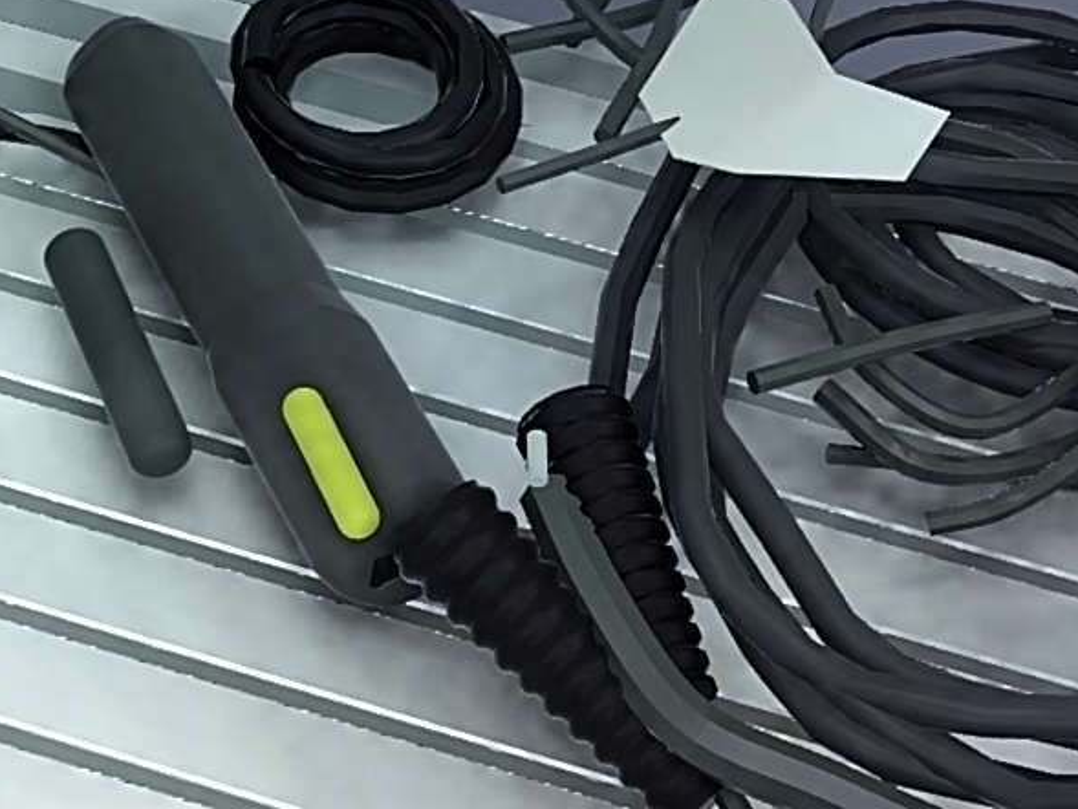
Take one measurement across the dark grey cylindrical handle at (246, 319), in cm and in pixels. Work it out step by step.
Real size ≈ 3.6 cm
Endpoints: (201, 346), (327, 271)
Size in the image = √((327 - 201)² + (346 - 271)²) = 147 px
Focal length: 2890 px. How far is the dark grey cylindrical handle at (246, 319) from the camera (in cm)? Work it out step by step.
Depth = focal length · real size / size in the image = 2890 · 3.6 / 147 = 70.8 cm
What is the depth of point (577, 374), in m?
0.710
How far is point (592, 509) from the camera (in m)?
0.626
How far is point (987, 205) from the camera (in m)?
0.706
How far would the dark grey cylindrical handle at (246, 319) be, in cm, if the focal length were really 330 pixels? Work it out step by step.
Depth = focal length · real size / size in the image = 330 · 3.6 / 147 = 8.1 cm
